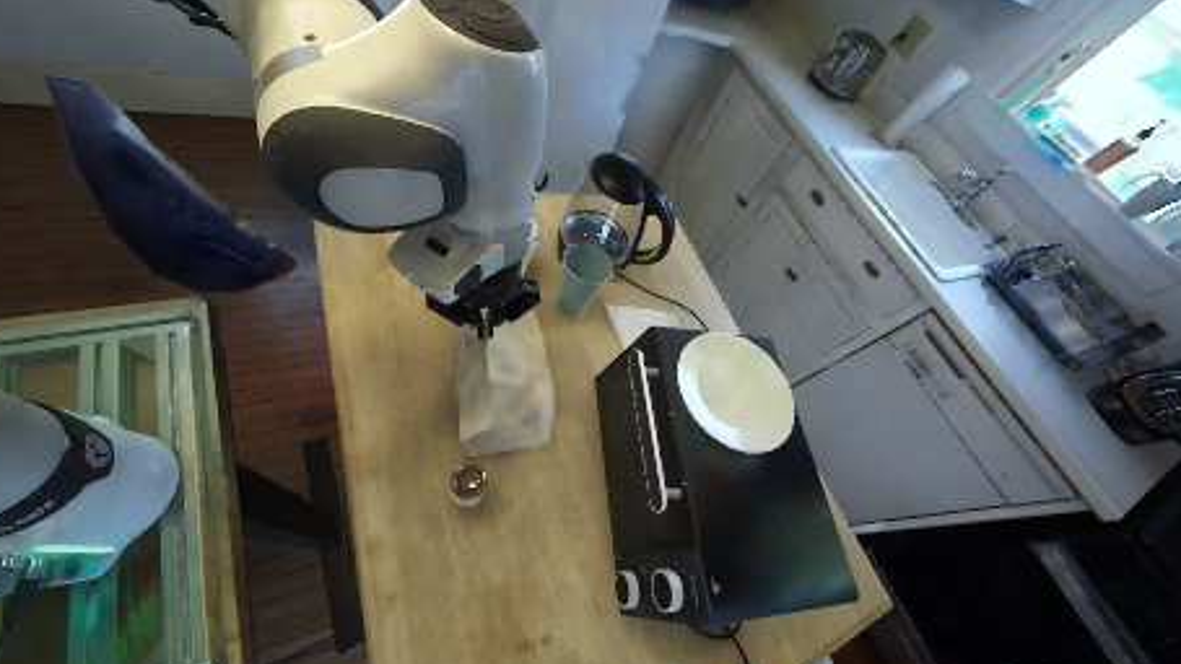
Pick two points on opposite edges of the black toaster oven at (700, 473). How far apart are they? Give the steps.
True size ≈ 28.3 cm
Edges: (607, 489), (812, 455)
Apparent size = √((812 − 607)² + (489 − 455)²) = 208 px
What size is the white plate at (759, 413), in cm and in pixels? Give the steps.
True size ≈ 17.1 cm
Edges: (687, 344), (783, 440)
Apparent size = √((783 − 687)² + (440 − 344)²) = 136 px
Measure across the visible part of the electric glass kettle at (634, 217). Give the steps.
True size ≈ 19.7 cm
Edges: (568, 201), (674, 228)
Apparent size = √((674 − 568)² + (228 − 201)²) = 109 px
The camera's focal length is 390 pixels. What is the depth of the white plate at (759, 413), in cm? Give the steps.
Depth = focal length × true size ÷ apparent size = 390 × 17.1 ÷ 136 = 49.0 cm
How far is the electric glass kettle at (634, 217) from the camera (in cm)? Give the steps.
Depth = focal length × true size ÷ apparent size = 390 × 19.7 ÷ 109 = 70.5 cm
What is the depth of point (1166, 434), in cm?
110.2
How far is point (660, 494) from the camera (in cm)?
42.7
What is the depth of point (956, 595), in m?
1.275
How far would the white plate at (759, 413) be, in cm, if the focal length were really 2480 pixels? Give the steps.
Depth = focal length × true size ÷ apparent size = 2480 × 17.1 ÷ 136 = 311.8 cm
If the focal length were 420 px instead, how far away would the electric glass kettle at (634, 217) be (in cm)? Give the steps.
Depth = focal length × true size ÷ apparent size = 420 × 19.7 ÷ 109 = 75.9 cm
